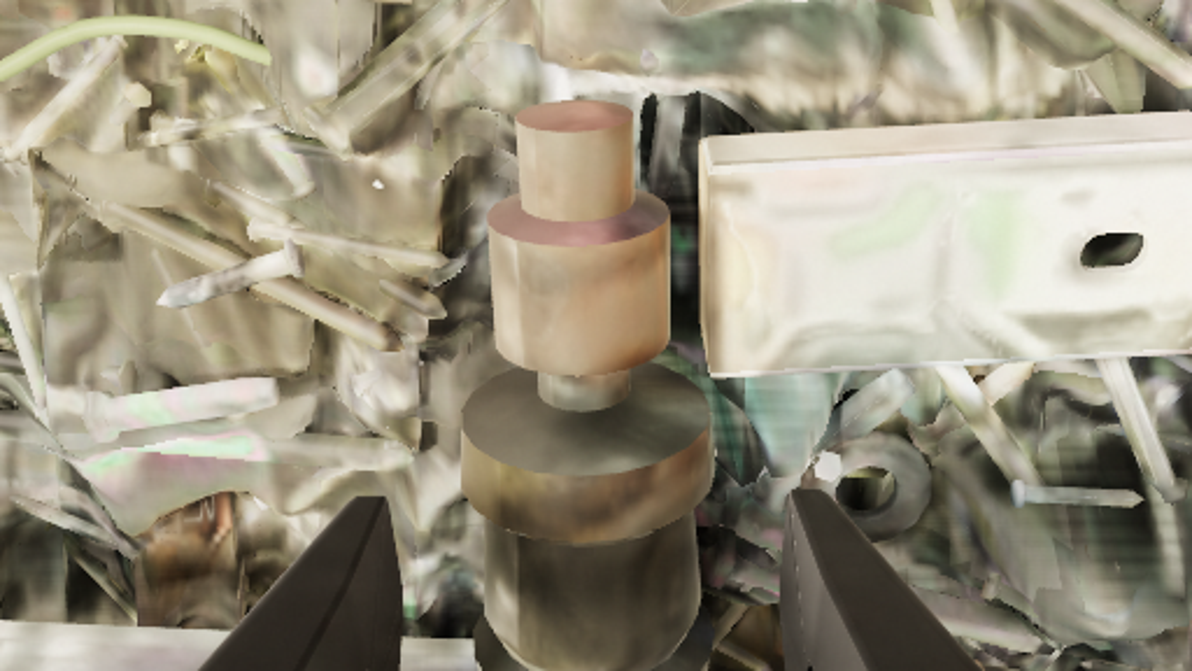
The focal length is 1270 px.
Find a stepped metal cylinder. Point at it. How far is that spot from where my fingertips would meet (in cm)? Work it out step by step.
Where the fingertips would meet: at (589, 543), depth ~ 11.3 cm
Stepped metal cylinder: at (597, 534), depth ~ 10.3 cm
Ahead = object depth - fingertip depth = 10.3 - 11.3 = -1.0 cm
Right of the fingertips ~ 0.1 cm
Down from the fingertips ~ -0.2 cm
Straight-line distance = sqrt(ahead**2 + right**2 + down**2) = sqrt((-1.0)**2 + 0.1**2 + (-0.2)**2) = 1.0 cm
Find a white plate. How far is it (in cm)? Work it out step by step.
Location: (960, 250)
Edge pixels: (941, 123), (953, 365)
Apparent span = sqrt((953 - 941)**2 + (365 - 123)**2) = 242 px
Actual span ~ 2.1 cm
Depth = focal length * actual span / apparent span = 1270 * 2.1 / 242 = 11.0 cm
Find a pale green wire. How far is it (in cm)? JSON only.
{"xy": [108, 24], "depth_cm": 11.7}
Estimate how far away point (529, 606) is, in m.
0.110
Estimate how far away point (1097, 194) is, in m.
0.101
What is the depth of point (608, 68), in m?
0.120
